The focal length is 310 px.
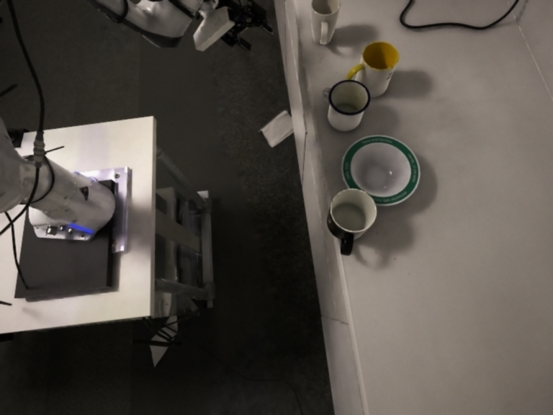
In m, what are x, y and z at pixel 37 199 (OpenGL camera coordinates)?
(-0.496, 0.017, -0.645)

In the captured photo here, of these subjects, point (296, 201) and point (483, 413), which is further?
point (296, 201)

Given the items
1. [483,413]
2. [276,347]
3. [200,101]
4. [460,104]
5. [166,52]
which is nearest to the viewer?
[483,413]

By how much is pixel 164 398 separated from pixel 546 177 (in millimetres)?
1620

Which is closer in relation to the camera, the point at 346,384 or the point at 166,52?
the point at 346,384

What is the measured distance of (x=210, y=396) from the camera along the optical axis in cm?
140.0

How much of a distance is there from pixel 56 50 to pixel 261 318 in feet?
7.184

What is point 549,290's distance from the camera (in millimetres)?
627

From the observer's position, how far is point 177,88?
1923 millimetres

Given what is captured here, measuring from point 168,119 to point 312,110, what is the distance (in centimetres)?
131.8

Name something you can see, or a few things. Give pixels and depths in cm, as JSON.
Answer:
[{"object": "plain white mug", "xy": [321, 12], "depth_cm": 80.8}, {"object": "white bowl", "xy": [388, 167], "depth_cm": 71.8}, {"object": "black patterned mug", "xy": [352, 217], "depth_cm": 68.2}]

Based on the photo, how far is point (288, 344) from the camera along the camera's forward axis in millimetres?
1447

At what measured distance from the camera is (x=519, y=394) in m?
0.576

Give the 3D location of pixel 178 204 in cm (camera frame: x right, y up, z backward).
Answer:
(-45.1, 1.5, -142.5)

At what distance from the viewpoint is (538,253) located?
64.9cm

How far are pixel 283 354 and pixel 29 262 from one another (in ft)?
3.489

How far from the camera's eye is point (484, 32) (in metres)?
0.827

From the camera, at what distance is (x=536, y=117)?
2.442 feet
